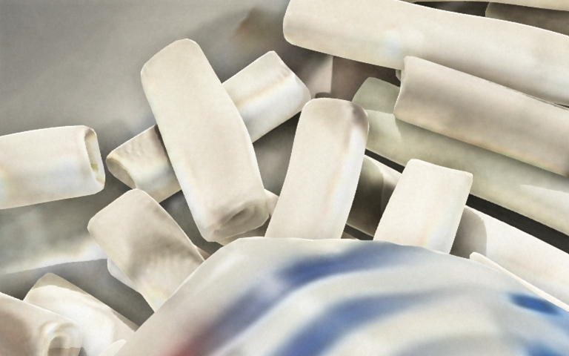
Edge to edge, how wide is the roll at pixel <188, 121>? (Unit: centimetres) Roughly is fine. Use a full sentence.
The roll at pixel <188, 121> is roughly 2 cm across.
